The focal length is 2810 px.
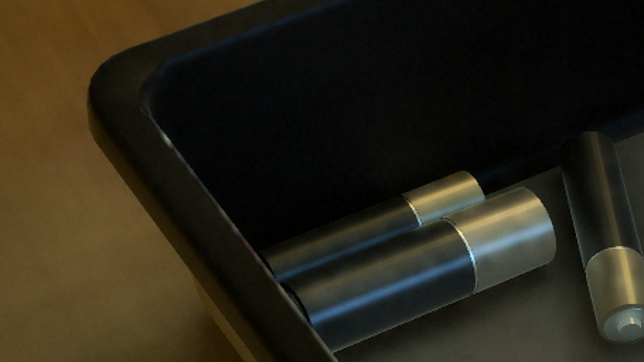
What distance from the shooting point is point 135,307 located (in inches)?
19.00

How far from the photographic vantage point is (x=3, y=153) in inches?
20.00

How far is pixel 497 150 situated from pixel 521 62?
18 mm

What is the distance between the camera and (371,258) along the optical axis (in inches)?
18.47

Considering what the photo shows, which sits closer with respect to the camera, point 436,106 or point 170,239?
point 170,239

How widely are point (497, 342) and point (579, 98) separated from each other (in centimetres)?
5.4

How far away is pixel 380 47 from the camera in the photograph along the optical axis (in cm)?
47.4

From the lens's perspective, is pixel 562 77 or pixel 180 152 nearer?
pixel 180 152

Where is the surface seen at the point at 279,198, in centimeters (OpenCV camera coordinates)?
(-0.7, 0.3, 48.0)

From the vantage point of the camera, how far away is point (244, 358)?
466mm

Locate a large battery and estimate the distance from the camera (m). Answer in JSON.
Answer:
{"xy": [481, 229], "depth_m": 0.475}

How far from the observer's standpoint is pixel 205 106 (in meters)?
0.461

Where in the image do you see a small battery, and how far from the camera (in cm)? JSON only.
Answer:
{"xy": [617, 258], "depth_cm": 47.6}

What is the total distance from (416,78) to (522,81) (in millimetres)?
23

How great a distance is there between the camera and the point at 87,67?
1.721 feet

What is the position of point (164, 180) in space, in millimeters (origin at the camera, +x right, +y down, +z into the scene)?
(-24, 0, 435)

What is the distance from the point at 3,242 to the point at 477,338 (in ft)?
0.280

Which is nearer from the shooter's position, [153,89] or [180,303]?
[153,89]

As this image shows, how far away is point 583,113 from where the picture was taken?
0.507 metres
